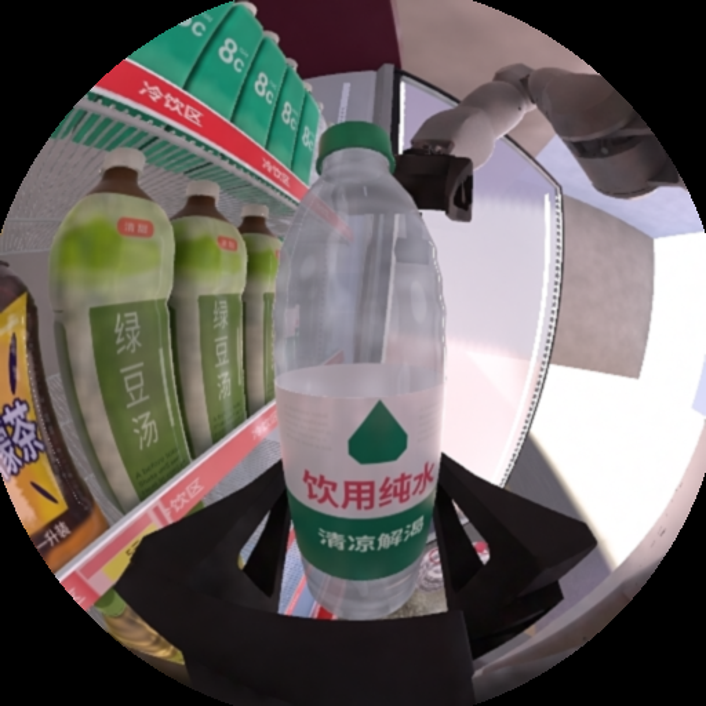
As for the green drink bottle at <127, 378> and the clear water bottle at <349, 305>, the farther away is the green drink bottle.
In this image, the depth of the surface at <488, 119> is roughly 249 millimeters.
The clear water bottle at <349, 305> and the green drink bottle at <127, 378> sit about 133 millimeters from each other.
The surface at <364, 447> and the white fridge shelf at <224, 166> sit about 202 millimeters from each other.
The camera is separated from the white fridge shelf at <224, 166> by 137 millimeters.
Of the surface at <208, 335> and the surface at <73, 368>, the one sitting further away is the surface at <208, 335>.
